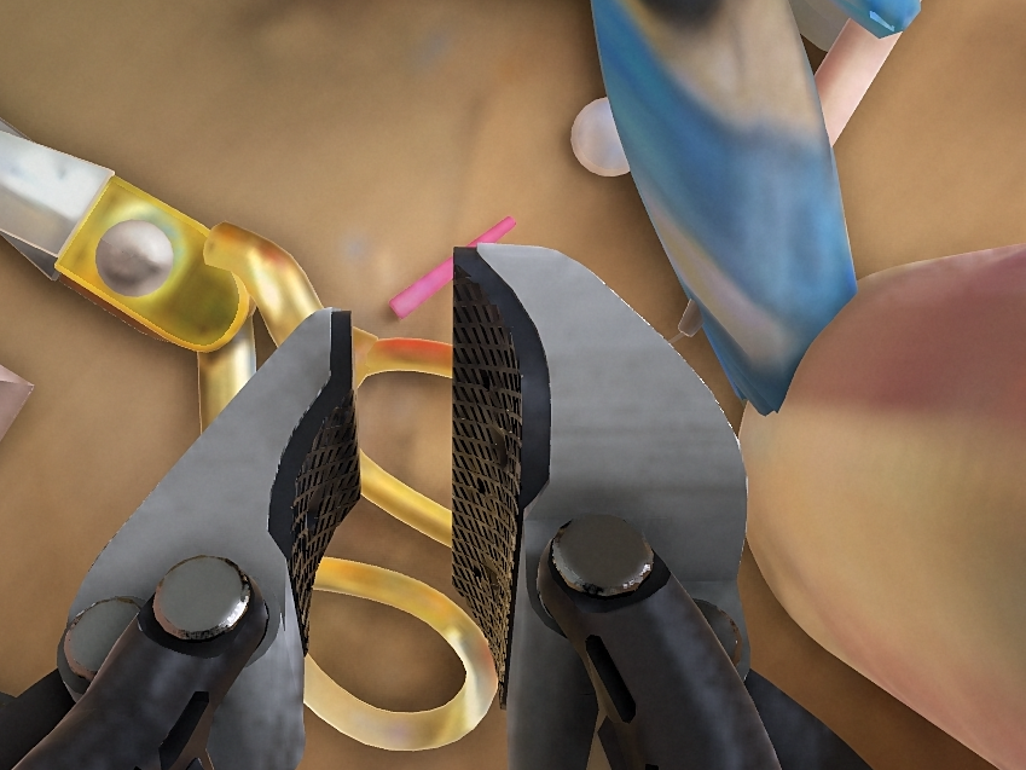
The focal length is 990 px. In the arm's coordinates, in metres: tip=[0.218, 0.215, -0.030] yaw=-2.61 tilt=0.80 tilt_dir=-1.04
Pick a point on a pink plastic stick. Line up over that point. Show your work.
Pink plastic stick: at (429, 283)
Going straight down, the gripper lands at: (408, 327)
Offset right in the image ≈ 0.005 m
Offset up in the image ≈ 0.008 m
Image right, in the arm's axes = (cos(yaw), sin(yaw)) = (cos(-2.61), sin(-2.61)) = (-0.862, -0.507)
Image up, in the arm's axes = (-sin(yaw), cos(yaw)) = (0.507, -0.862)
Move = offset right × image right + offset up × image up = 0.005 × (-0.862, -0.507) + 0.008 × (0.507, -0.862) = (0.000, -0.009) m
Goal = tip + move = (0.218, 0.215) + (0.000, -0.009) = (0.218, 0.206) m
Length of the move = √(0.000² + (-0.009)²) = 0.009 m
Lined up to begin with (within 0.02 m)? 0.009 < 0.02, so yes
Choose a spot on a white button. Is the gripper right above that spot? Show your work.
White button: at (600, 125)
Going straight down, the gripper lands at: (408, 327)
Offset right in the image ≈ 0.037 m
Offset up in the image ≈ 0.037 m
Image right, in the arm's axes = (cos(yaw), sin(yaw)) = (cos(-2.61), sin(-2.61)) = (-0.862, -0.507)
Image up, in the arm's axes = (-sin(yaw), cos(yaw)) = (0.507, -0.862)
Move = offset right × image right + offset up × image up = 0.037 × (-0.862, -0.507) + 0.037 × (0.507, -0.862) = (-0.013, -0.051) m
Goal = tip + move = (0.218, 0.215) + (-0.013, -0.051) = (0.205, 0.164) m
Length of the move = √((-0.013)² + (-0.051)²) = 0.053 m
Lined up (within 0.02 m)? 0.053 ≥ 0.02, so no
